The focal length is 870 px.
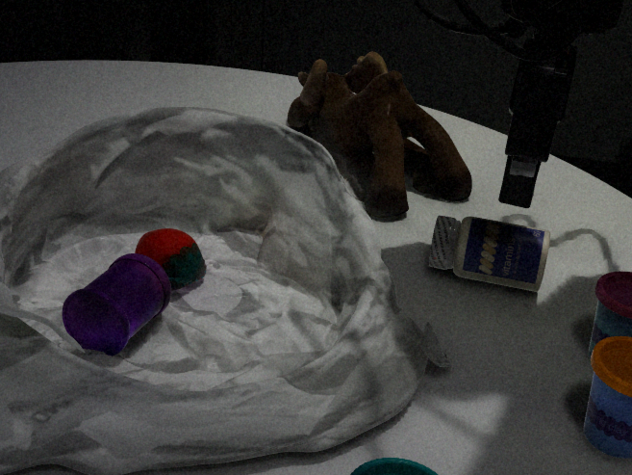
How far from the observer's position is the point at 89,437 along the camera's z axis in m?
0.455

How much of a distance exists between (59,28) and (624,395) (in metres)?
1.568

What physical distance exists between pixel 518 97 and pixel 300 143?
0.623ft

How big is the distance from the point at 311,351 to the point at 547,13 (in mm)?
258

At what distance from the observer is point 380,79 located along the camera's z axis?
769 mm

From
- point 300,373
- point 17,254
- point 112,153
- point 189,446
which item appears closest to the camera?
point 189,446

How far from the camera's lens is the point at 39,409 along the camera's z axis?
17.99 inches

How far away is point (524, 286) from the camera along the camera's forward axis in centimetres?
64.7

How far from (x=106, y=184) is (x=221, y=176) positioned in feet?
0.290

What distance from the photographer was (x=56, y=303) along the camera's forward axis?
1.923 feet

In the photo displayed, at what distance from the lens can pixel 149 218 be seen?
682mm

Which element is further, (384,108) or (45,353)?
(384,108)

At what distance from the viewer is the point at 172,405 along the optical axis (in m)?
0.470

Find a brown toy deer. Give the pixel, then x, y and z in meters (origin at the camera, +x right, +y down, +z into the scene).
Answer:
(359, 125), at (0.039, -0.101, 0.795)

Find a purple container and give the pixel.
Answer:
(119, 299)

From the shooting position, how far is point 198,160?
66.6 cm

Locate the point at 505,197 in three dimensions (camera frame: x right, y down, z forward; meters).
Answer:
(0.128, -0.027, 0.593)

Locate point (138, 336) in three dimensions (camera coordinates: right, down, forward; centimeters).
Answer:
(-11.6, 6.5, 57.0)
